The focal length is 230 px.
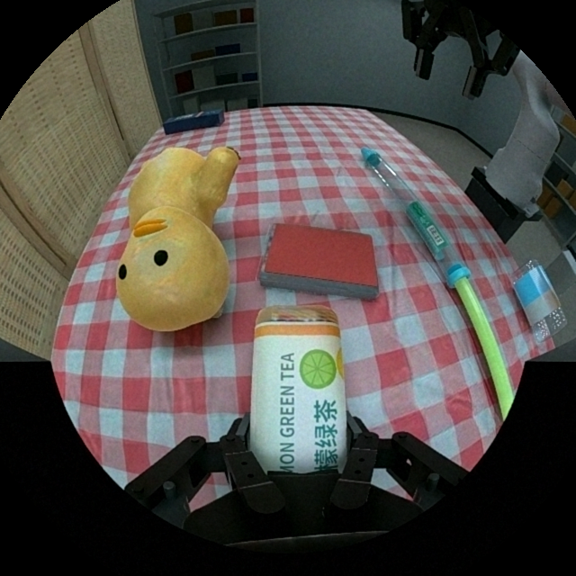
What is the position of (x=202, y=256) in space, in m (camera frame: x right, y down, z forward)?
(-0.056, -0.021, 0.142)

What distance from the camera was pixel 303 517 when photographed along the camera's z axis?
0.049 m

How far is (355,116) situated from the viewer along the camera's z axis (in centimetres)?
54.6

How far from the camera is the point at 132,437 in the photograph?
14.5 cm

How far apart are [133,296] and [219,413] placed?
11.4cm

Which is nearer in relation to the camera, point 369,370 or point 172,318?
point 172,318

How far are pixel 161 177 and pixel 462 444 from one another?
14.64 inches

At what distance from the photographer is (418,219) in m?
0.258

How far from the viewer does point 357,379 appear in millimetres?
181

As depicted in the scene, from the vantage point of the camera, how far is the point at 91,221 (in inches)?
16.86

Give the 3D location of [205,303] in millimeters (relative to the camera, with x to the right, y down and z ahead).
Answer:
(-59, 11, 156)

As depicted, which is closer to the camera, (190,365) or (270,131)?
(190,365)

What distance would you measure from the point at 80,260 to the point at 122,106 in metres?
0.543

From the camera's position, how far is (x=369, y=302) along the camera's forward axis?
220 millimetres

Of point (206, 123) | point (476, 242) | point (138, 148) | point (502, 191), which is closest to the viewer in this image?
point (476, 242)

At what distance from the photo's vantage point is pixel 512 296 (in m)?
0.223

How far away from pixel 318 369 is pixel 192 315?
9.7 centimetres
